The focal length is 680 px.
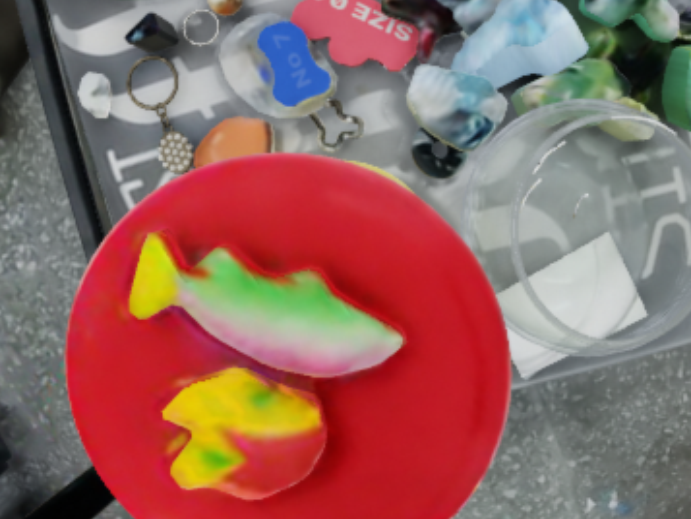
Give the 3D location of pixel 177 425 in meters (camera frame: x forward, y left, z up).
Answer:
(0.126, 0.032, -0.032)

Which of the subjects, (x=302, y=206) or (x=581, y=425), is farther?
(x=581, y=425)

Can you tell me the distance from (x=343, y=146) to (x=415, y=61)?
46 millimetres

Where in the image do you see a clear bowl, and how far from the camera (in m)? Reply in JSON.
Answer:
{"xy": [589, 233], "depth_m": 0.270}

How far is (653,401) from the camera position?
67.1cm

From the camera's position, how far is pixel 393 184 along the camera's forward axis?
4.68 inches

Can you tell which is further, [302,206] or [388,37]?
[388,37]

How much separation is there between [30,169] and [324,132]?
51.0 centimetres

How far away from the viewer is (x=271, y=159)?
0.118m

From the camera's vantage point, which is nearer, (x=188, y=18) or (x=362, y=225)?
(x=362, y=225)

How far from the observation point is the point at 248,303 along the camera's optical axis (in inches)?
4.46

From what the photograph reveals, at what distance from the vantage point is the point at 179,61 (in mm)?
273

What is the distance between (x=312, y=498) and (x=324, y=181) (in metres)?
0.060

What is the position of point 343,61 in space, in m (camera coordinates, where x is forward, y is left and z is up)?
(0.265, -0.001, 0.079)

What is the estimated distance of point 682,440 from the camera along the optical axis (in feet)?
2.216

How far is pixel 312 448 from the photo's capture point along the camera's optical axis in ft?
0.386

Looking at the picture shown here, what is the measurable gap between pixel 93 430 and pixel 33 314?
24.70 inches

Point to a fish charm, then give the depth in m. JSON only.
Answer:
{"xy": [231, 448], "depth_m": 0.118}

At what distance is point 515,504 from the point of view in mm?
692
